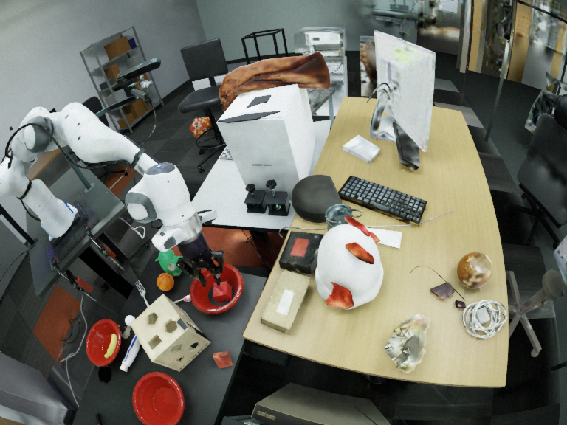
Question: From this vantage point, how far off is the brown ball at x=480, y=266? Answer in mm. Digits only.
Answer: 554

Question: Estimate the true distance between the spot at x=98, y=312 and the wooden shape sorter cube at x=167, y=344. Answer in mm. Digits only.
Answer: 1631

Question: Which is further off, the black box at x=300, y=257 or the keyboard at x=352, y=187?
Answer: keyboard

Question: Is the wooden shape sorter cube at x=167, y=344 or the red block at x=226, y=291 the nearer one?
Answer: wooden shape sorter cube

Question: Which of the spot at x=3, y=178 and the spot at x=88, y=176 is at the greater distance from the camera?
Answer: spot at x=88, y=176

